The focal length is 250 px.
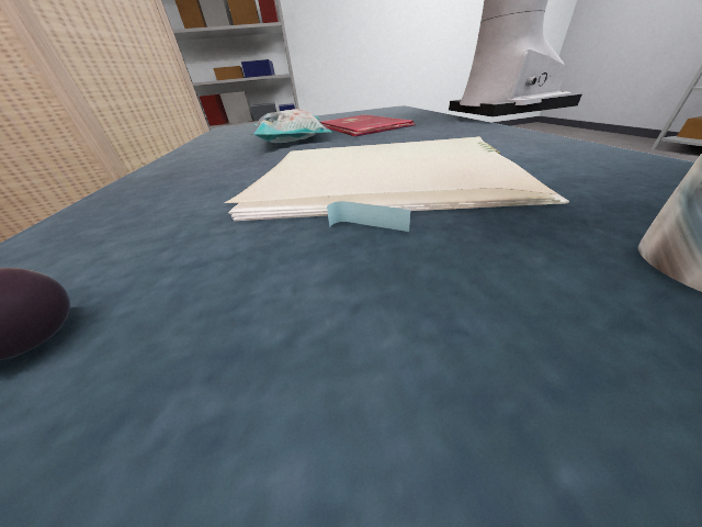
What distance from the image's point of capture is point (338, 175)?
0.28 m

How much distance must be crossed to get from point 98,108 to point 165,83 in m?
0.31

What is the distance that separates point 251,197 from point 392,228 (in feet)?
0.49

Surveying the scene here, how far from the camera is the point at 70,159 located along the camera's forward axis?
815mm

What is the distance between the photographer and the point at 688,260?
123 mm

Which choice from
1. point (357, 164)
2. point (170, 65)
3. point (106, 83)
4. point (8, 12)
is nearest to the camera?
point (357, 164)

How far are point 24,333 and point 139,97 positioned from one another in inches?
48.24

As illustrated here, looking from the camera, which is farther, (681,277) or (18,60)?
(18,60)

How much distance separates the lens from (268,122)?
0.48m

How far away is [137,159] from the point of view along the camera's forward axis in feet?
3.06

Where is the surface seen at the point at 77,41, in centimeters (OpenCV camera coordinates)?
(-83.8, -68.0, 75.1)

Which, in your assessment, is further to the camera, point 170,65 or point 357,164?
point 170,65

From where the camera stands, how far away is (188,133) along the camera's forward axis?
1121 millimetres

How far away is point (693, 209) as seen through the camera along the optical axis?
0.388ft

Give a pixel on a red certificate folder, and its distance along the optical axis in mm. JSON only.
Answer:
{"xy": [371, 126], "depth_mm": 542}

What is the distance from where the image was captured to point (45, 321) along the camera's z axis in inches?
4.77

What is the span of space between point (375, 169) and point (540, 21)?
499 mm

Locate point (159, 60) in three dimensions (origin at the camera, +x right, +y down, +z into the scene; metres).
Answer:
(-0.765, -0.808, 0.980)

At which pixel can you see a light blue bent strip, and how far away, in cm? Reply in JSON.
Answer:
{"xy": [372, 216], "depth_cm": 19.8}
